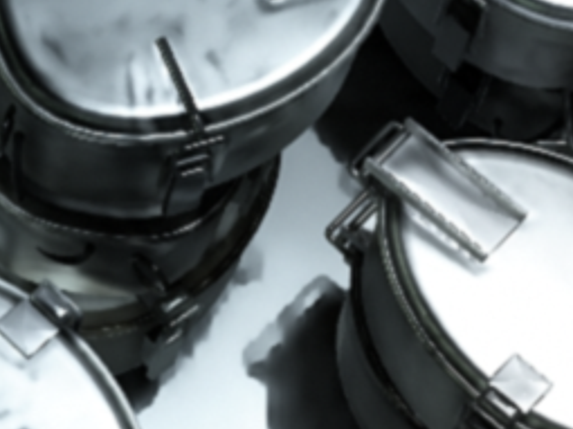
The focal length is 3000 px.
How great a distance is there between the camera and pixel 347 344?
1.32m

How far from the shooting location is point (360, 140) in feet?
4.59

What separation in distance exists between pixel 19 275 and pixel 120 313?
0.05m

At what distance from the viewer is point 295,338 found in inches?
53.08

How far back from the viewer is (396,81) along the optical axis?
4.651 feet

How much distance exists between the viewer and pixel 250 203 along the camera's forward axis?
4.152ft

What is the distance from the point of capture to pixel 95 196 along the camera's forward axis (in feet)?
3.94

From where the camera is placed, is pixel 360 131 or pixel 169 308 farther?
pixel 360 131

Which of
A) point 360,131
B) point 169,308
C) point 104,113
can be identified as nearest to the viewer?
point 104,113

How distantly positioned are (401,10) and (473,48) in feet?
0.30

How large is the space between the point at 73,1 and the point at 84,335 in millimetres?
162

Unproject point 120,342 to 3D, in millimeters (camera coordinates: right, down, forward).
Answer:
(-71, 55, 1287)

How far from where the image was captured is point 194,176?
117.8 centimetres

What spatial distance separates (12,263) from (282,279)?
15.6 centimetres

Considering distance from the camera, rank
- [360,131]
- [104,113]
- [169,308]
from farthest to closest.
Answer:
[360,131] > [169,308] > [104,113]

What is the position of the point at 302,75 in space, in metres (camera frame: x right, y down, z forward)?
(0.006, -0.055, 1.175)

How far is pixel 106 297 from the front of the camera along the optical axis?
1.27m

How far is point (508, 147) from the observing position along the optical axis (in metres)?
1.26

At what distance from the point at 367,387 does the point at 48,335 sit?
0.18 m

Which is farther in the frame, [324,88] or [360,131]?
[360,131]

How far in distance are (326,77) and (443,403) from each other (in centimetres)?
14.9

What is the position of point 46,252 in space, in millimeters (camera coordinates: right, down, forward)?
(-99, 16, 1231)

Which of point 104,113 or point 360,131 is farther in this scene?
point 360,131
